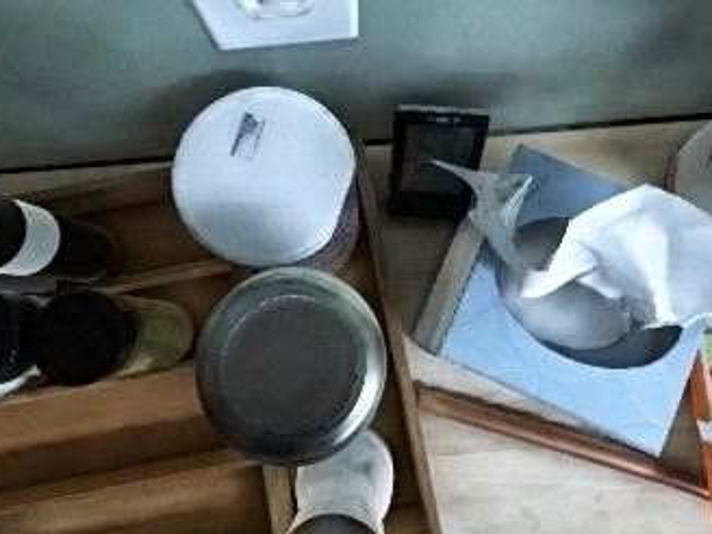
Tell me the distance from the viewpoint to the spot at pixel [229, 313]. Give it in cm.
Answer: 16.3 centimetres
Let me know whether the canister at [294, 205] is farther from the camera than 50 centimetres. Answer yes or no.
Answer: no
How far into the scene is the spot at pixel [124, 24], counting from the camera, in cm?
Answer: 21.4 centimetres
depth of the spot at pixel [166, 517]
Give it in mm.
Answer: 342 millimetres
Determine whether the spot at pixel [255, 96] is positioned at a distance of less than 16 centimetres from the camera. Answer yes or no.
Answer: no
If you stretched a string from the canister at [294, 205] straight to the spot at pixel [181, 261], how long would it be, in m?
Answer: 0.174 metres
